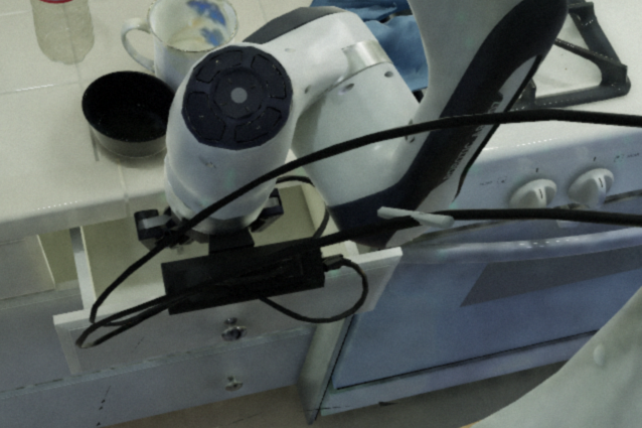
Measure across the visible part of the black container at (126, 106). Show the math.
Real span ~ 8.8 cm
Opposite edges: (118, 154), (133, 71)
Span in pixels = sqrt((133 - 118)**2 + (154 - 71)**2) = 84 px
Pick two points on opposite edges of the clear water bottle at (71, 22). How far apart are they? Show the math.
Real span ~ 6.2 cm
Opposite edges: (34, 27), (92, 20)
Span in pixels = sqrt((92 - 34)**2 + (27 - 20)**2) = 58 px
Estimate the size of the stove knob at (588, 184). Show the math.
Real span ~ 3.8 cm
Opposite edges: (575, 178), (605, 193)
Span in pixels = sqrt((605 - 575)**2 + (193 - 178)**2) = 34 px
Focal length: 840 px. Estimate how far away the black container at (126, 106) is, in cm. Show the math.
Distance = focal length * real span / span in pixels = 840 * 8.8 / 84 = 88.0 cm
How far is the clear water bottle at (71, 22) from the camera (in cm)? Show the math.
Distance = focal length * real span / span in pixels = 840 * 6.2 / 58 = 89.8 cm
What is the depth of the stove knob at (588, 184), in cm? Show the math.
Distance = focal length * real span / span in pixels = 840 * 3.8 / 34 = 93.9 cm
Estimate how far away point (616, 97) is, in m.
0.958
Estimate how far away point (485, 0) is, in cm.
41.2
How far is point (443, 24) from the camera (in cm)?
43.2
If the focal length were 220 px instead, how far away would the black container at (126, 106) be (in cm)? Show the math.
Distance = focal length * real span / span in pixels = 220 * 8.8 / 84 = 23.0 cm
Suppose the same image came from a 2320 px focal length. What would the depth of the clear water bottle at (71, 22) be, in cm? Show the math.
Distance = focal length * real span / span in pixels = 2320 * 6.2 / 58 = 248.0 cm
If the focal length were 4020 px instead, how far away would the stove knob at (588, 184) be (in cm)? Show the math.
Distance = focal length * real span / span in pixels = 4020 * 3.8 / 34 = 449.3 cm
